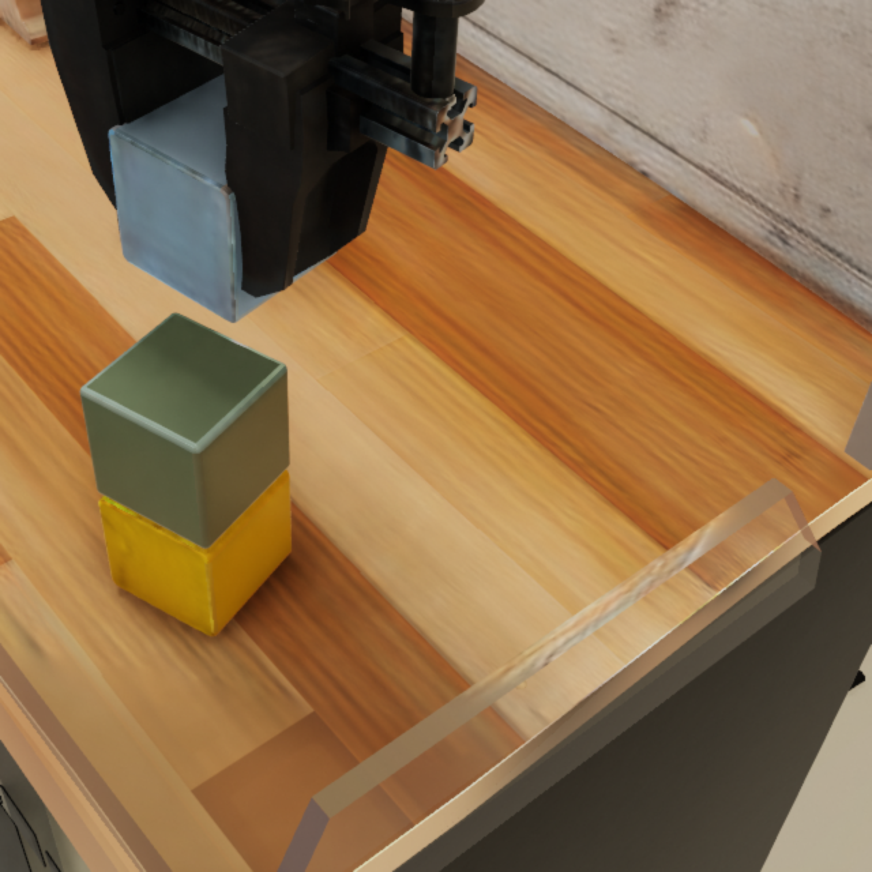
The physical width of the green block at (217, 412) comes out to 1.8 inches.
The green block at (217, 412) is at a depth of 10.1 inches.
